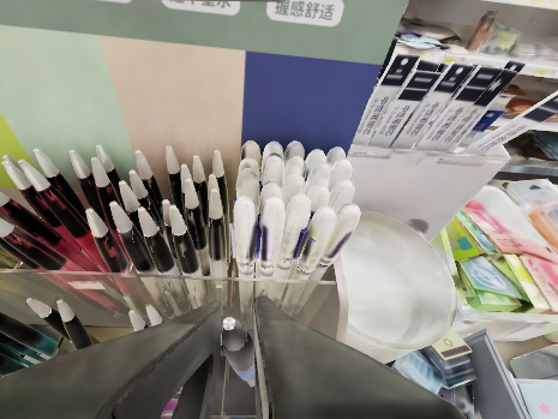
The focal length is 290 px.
Let me know the depth of the surface at x=263, y=322. Reply in plain English. Its depth is about 6.4cm.
Let me know the depth of the surface at x=161, y=125. Reply in plain English. Its depth is about 15.3cm.
Let me know the depth of the refills @ x=463, y=90. Reply in plain English. Its depth is about 27.6cm.
Let me know the depth of the surface at x=59, y=12. Reply in plain English. Its depth is about 10.7cm.
